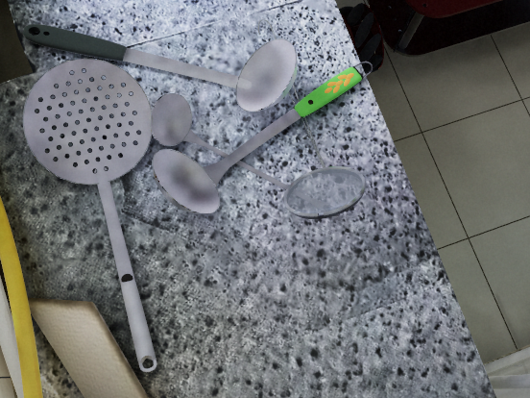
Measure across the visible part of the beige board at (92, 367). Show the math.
True size: about 5.8 cm
Opposite edges: (73, 380), (121, 350)
Apparent size = sqrt((121 - 73)^2 + (380 - 350)^2) = 57 px
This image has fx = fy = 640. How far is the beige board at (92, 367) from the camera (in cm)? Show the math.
Depth = focal length * true size / apparent size = 640 * 5.8 / 57 = 65.1 cm
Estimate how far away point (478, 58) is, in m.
1.760
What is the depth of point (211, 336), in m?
0.717
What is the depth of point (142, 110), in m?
0.749
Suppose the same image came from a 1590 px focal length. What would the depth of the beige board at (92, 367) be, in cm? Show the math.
Depth = focal length * true size / apparent size = 1590 * 5.8 / 57 = 161.8 cm
